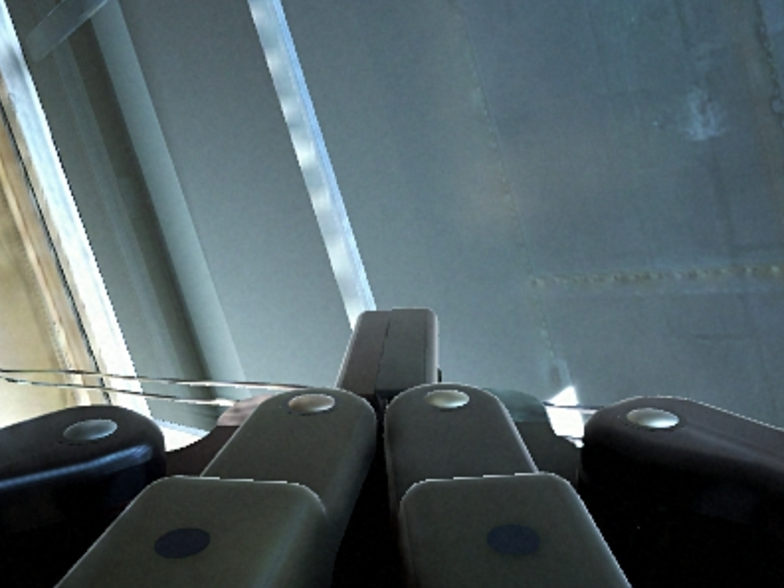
State the lateral offset of the spot at <80, 226> with respect to the gripper tips.

The side offset from the fingertips to the spot at <80, 226> works out to 22.0 cm to the left.

What forward distance along the tool axis separates the fingertips from the spot at <62, 246>?

The approach depth from the fingertips to the spot at <62, 246> is about 37.3 cm.

With 30 cm more along my pointing direction, would I still be short of the spot at <80, 226>?

yes

